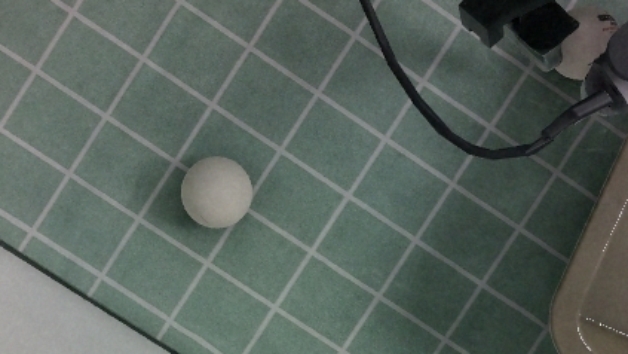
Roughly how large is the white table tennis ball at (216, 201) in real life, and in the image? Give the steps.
Actual size ≈ 3.9 cm
Endpoints: (216, 156), (216, 227)
Size in pixels = 227 - 156 = 71 px
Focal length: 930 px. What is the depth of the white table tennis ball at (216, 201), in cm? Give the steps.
Distance = focal length × actual size / size in pixels = 930 × 3.9 / 71 = 51.1 cm
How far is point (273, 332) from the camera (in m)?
0.55
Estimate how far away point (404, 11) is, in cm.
53.9
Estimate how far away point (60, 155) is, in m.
0.54
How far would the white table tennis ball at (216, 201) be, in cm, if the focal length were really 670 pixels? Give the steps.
Distance = focal length × actual size / size in pixels = 670 × 3.9 / 71 = 36.8 cm
